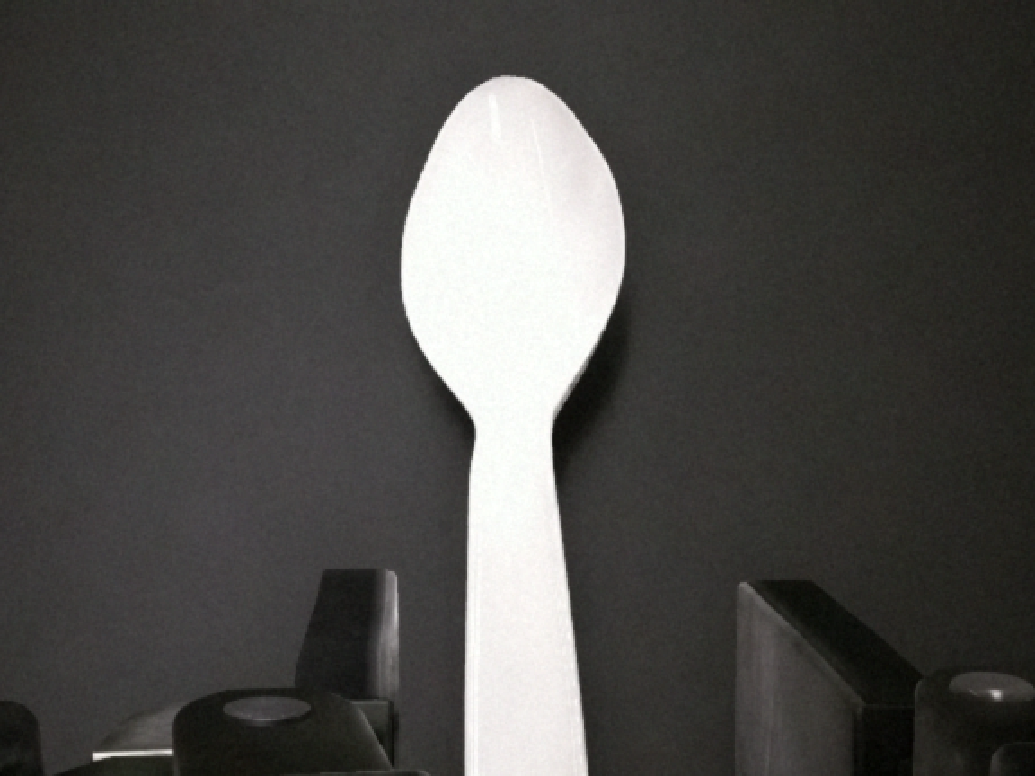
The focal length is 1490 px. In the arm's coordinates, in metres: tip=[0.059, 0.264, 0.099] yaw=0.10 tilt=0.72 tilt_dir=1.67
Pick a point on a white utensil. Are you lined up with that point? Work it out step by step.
White utensil: at (511, 309)
Spot straight below the gripper: below the image
Offset right in the image ≈ -0.001 m
Offset up in the image ≈ 0.070 m
Image right, in the arm's axes = (cos(yaw), sin(yaw)) = (cos(0.10), sin(0.10)) = (0.995, 0.100)
Image up, in the arm's axes = (-sin(yaw), cos(yaw)) = (-0.100, 0.995)
Move = offset right × image right + offset up × image up = -0.001 × (0.995, 0.100) + 0.070 × (-0.100, 0.995) = (-0.008, 0.070) m
New position = tip + move = (0.059, 0.264) + (-0.008, 0.070) = (0.051, 0.334) m
Distance to move = √((-0.008)² + 0.070²) = 0.070 m
Lined up (within 0.02 m)? 0.070 ≥ 0.02, so no
